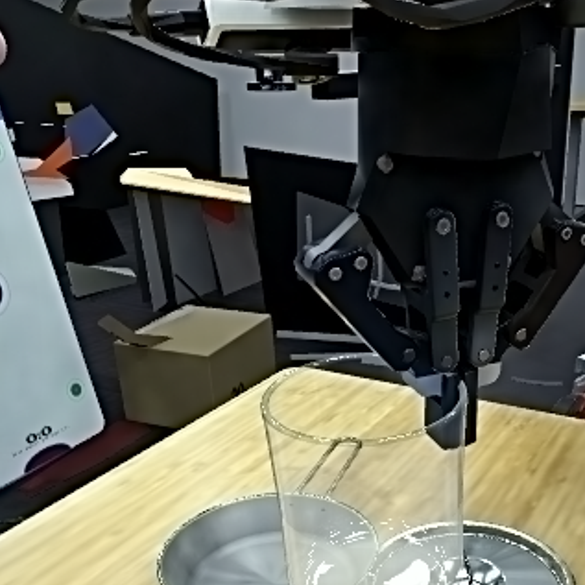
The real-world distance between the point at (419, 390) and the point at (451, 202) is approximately 3 inches.
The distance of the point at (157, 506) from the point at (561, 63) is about 34 inches.
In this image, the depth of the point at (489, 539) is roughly 18 inches.
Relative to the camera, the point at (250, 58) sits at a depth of 12 inches.
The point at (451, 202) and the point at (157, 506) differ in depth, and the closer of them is the point at (451, 202).
